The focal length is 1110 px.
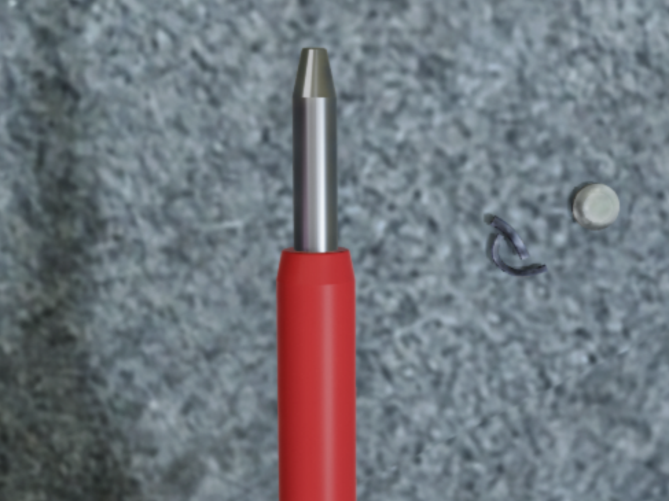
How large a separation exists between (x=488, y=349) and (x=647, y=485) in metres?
0.030

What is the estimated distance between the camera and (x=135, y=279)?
151 mm

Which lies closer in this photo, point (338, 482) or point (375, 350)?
point (338, 482)

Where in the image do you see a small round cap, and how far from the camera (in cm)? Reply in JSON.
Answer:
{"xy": [592, 205], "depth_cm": 14.7}

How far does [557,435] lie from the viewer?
0.154 meters

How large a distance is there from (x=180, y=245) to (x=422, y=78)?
0.129ft

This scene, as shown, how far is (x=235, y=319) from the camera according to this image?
0.499ft

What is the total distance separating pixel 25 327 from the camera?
6.01 inches

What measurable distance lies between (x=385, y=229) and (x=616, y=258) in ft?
0.105

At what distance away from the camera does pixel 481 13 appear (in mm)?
146

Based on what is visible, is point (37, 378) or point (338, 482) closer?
point (338, 482)

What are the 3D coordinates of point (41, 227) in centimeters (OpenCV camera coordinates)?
(-3.9, -0.3, 15.1)

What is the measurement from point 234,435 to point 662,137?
0.234 ft

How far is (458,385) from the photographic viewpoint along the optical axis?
153 mm

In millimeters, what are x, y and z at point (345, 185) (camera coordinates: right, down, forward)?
(1, -9, 149)

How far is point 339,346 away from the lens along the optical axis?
0.091 m

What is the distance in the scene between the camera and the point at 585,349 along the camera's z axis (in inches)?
5.99
